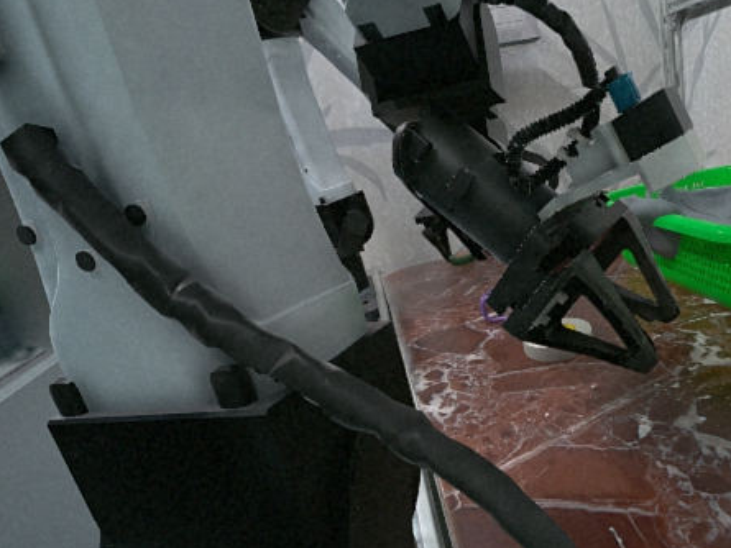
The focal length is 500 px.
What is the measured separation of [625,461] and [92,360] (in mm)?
285

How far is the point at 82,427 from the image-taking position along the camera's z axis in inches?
5.90

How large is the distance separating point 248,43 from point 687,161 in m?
0.197

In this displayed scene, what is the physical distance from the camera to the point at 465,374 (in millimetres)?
476

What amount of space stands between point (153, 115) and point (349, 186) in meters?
0.608

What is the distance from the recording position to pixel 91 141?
0.129 metres

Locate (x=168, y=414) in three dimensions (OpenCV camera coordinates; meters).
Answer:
(-0.041, 0.035, 0.135)

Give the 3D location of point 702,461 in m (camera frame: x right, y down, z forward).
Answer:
(0.212, 0.119, 0.252)

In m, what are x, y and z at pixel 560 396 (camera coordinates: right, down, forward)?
(0.169, 0.105, 0.380)

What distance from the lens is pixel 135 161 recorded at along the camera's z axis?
126 millimetres

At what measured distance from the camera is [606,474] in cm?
27.5

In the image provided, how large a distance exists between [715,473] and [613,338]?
21.6cm

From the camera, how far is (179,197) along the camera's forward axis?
0.127 m

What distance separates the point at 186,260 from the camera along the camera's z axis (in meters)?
0.128

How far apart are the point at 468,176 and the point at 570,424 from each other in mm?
199

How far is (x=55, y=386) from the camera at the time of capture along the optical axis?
0.505 ft

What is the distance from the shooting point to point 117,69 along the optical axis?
124mm
